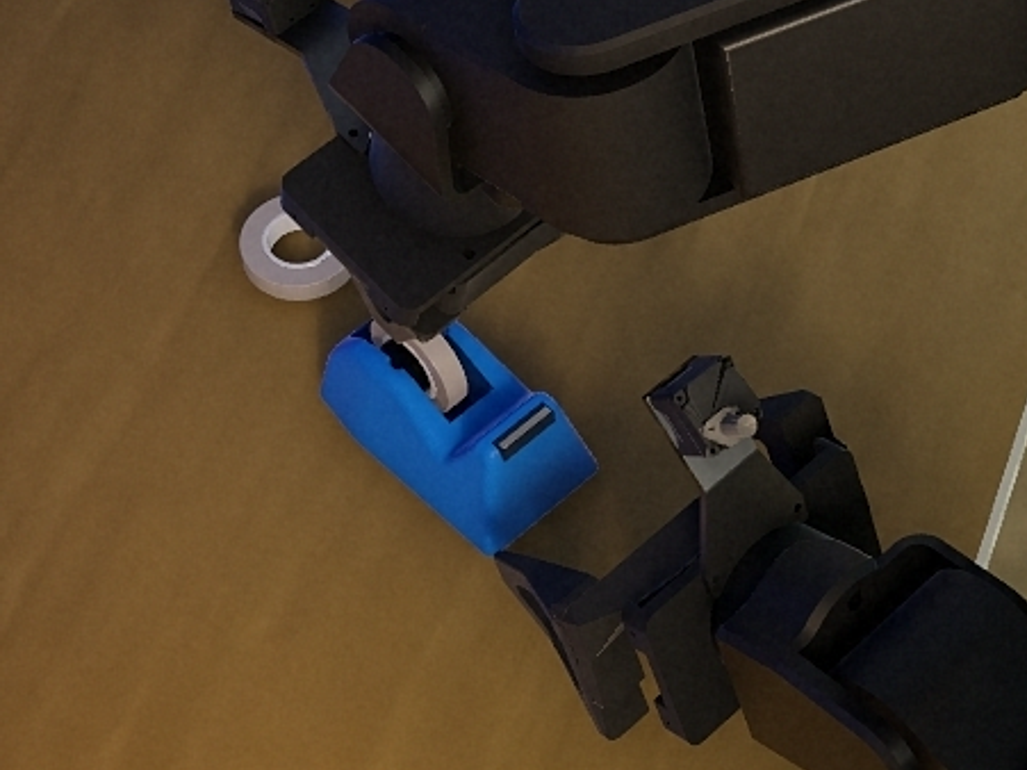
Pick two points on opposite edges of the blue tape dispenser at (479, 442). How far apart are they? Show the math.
True span ≈ 10.5 cm
Edge pixels: (355, 332), (552, 507)
Apparent span = √((552 − 355)² + (507 − 332)²) = 264 px
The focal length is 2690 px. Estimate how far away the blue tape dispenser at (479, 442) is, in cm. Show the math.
Distance = focal length × true span / apparent span = 2690 × 10.5 / 264 = 107.0 cm
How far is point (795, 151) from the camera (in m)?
0.80
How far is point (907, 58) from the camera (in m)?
0.80
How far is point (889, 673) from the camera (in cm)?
85.7
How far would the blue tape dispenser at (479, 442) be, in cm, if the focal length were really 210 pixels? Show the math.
Distance = focal length × true span / apparent span = 210 × 10.5 / 264 = 8.4 cm
